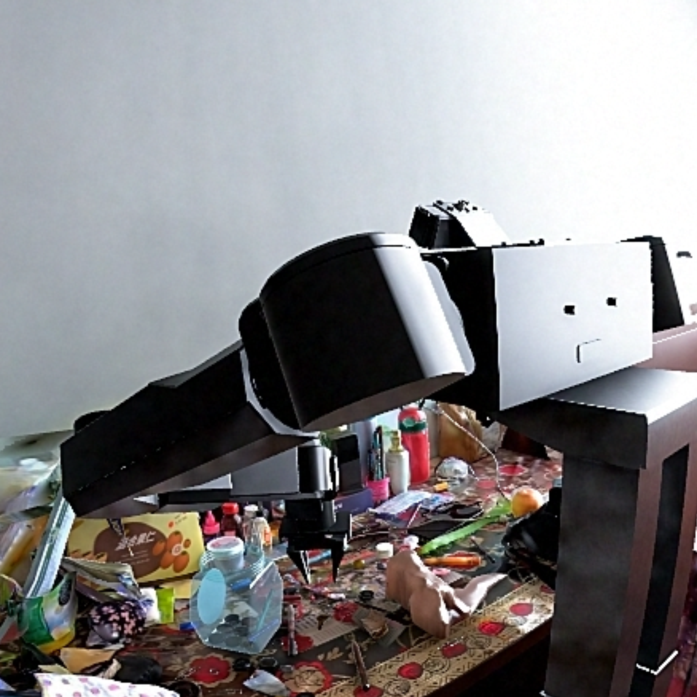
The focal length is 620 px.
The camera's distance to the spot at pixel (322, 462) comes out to 780 millimeters.
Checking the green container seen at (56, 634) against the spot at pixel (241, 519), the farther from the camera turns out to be the spot at pixel (241, 519).
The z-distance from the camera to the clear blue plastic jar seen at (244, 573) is 795 millimeters.
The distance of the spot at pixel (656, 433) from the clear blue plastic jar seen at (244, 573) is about 590 millimeters.
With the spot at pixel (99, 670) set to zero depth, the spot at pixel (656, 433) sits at -310 millimeters.
